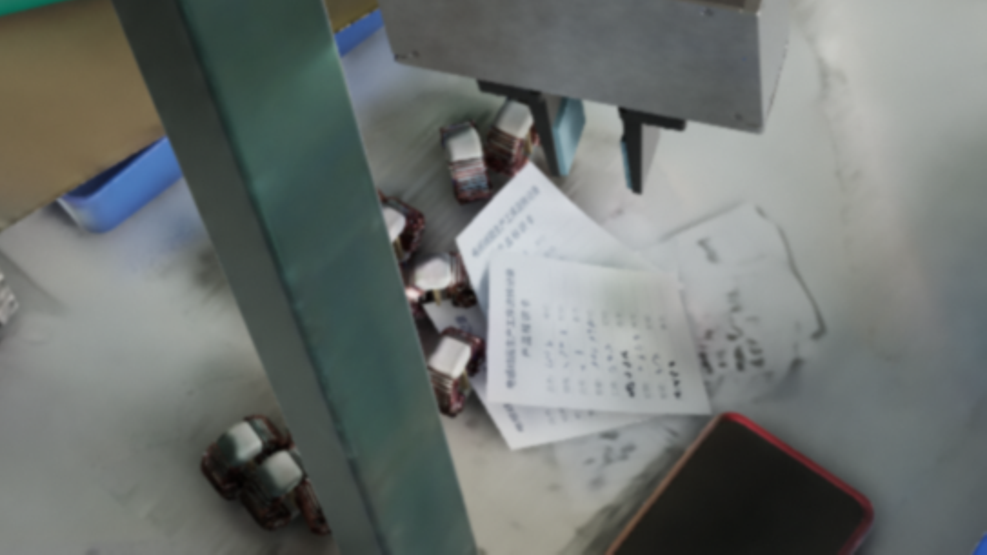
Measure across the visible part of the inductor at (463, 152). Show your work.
Physical size ~ 3.6 cm
Opposite edges: (456, 123), (475, 201)
Size in the image = sqrt((475 - 456)**2 + (201 - 123)**2) = 80 px
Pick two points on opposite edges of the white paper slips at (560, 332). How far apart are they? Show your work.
Physical size ~ 12.2 cm
Opposite edges: (528, 164), (581, 434)
Size in the image = sqrt((581 - 528)**2 + (434 - 164)**2) = 275 px
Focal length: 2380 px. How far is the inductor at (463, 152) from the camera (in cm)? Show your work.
Depth = focal length * physical size / size in the image = 2380 * 3.6 / 80 = 107.1 cm
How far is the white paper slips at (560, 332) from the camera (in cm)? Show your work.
Depth = focal length * physical size / size in the image = 2380 * 12.2 / 275 = 105.6 cm
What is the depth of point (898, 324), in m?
1.02
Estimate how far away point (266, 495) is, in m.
0.98
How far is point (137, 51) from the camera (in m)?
0.62
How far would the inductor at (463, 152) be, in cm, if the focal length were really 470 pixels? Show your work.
Depth = focal length * physical size / size in the image = 470 * 3.6 / 80 = 21.1 cm
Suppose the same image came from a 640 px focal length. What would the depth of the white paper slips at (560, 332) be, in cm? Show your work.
Depth = focal length * physical size / size in the image = 640 * 12.2 / 275 = 28.4 cm
